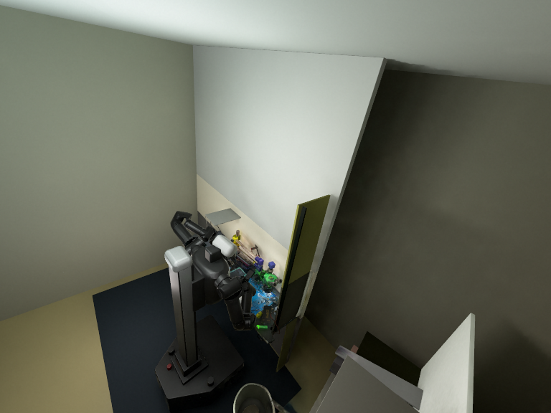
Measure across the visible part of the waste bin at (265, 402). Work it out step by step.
Actual span: about 28.8 cm
Opposite edges: (235, 397), (271, 397)
Span in pixels = 271 - 235 = 36 px
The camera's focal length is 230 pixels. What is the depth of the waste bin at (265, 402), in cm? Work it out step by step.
Distance = focal length * actual span / span in pixels = 230 * 28.8 / 36 = 184.0 cm
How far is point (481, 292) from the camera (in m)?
1.361
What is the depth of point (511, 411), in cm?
137.7
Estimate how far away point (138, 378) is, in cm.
200.4
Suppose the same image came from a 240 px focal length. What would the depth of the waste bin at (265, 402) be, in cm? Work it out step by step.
Distance = focal length * actual span / span in pixels = 240 * 28.8 / 36 = 192.0 cm
